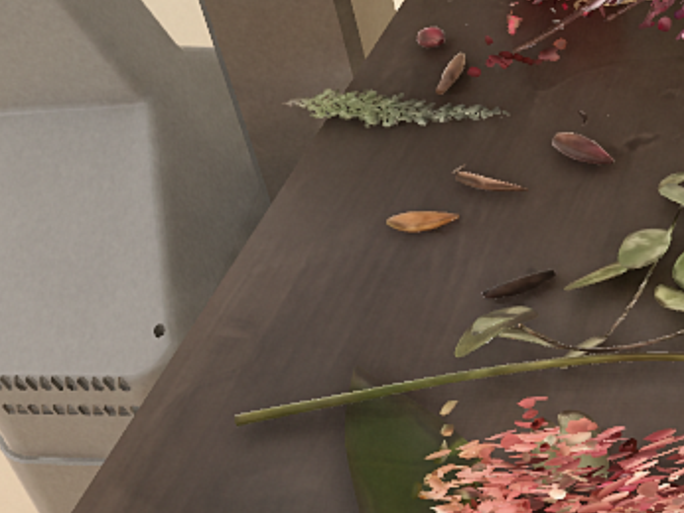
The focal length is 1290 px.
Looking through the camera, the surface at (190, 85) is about 115.5 cm away.
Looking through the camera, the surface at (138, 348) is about 103.7 cm away.
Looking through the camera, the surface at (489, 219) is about 48.6 cm away.
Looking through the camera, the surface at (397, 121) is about 54.9 cm away.
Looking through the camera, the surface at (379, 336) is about 45.0 cm away.
